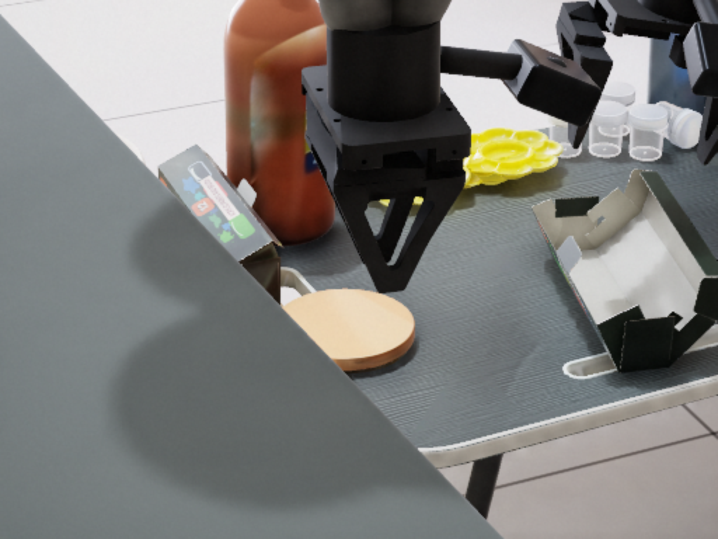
- farther item, pixel column 91, row 134 vs the small clear pot at column 610, row 148: The small clear pot at column 610, row 148.
- depth gap pixel column 306, row 16 vs pixel column 14, row 139: 56.6 cm.
- lens-to-yellow flower palette at column 497, row 153 distance: 152.0 cm.
- pixel column 330, row 455 depth from viewpoint: 58.3 cm.
